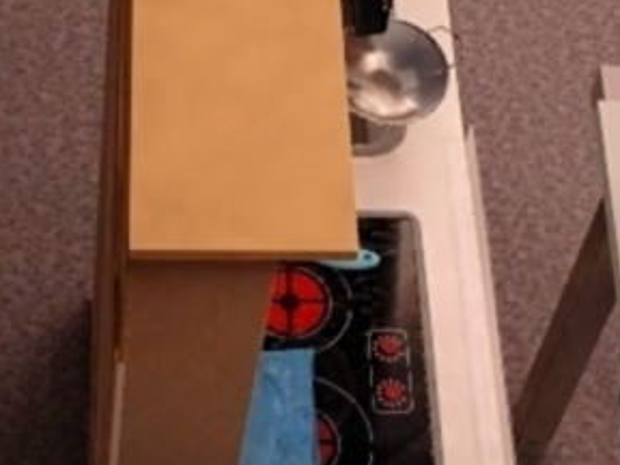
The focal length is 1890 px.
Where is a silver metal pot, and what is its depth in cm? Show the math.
Location: (379, 93)
Edge pixels: (403, 19), (403, 124)
Span in the image = 124 - 19 = 105 px
True span ≈ 8.8 cm
Depth = focal length × true span / span in the image = 1890 × 8.8 / 105 = 158.4 cm
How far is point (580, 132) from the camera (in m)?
2.394
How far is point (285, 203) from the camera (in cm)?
95.5
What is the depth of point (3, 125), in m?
2.228
